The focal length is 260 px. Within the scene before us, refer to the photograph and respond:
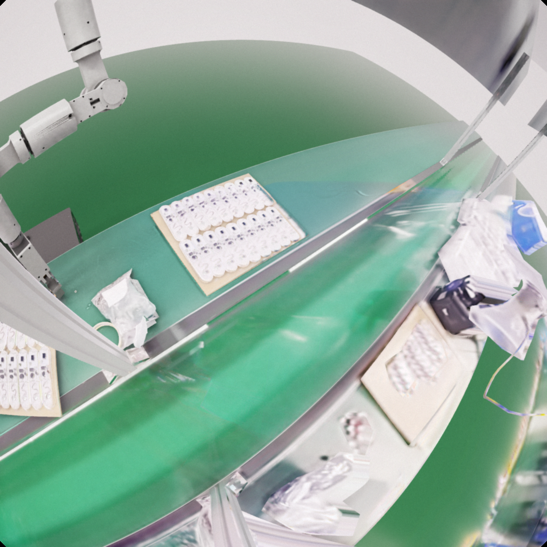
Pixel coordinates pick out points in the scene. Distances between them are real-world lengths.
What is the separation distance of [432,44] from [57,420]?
111.5 cm

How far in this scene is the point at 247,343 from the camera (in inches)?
24.24

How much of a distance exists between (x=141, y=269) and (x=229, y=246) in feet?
0.793

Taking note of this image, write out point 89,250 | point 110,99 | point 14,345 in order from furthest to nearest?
point 89,250, point 14,345, point 110,99

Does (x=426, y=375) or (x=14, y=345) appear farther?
(x=426, y=375)

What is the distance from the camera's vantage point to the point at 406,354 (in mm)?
678

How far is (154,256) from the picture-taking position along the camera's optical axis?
0.646 meters

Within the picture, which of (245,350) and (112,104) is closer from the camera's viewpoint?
(112,104)

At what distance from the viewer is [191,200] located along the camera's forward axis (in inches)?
29.22

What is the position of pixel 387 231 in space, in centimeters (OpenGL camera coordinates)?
(43.4, 15.8, -92.9)

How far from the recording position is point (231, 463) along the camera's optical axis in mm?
472

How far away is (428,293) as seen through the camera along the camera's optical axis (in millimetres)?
821

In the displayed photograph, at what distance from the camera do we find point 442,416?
62.4cm

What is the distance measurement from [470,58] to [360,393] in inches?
39.22

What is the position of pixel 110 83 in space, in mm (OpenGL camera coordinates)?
(-309, 358, -339)

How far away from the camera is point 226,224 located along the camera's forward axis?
0.731m

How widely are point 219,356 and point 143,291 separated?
0.801 feet
